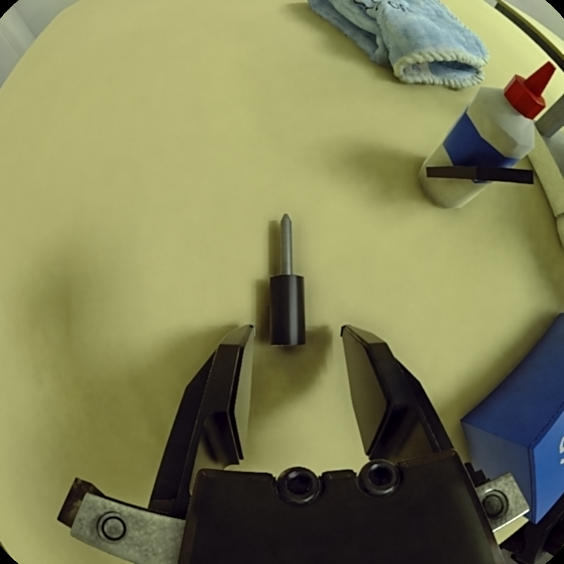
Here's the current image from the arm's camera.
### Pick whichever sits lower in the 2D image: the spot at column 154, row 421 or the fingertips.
the spot at column 154, row 421

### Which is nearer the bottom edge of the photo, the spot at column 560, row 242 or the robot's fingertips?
the robot's fingertips

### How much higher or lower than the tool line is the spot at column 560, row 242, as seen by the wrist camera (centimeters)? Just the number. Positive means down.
-3.9

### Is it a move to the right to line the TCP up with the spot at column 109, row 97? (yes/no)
no

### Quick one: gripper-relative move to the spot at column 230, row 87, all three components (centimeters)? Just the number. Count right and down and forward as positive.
-4.2, -12.4, +9.3

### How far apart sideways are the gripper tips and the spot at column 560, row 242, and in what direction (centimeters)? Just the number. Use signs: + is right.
+21.1

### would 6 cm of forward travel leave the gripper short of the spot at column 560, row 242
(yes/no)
no

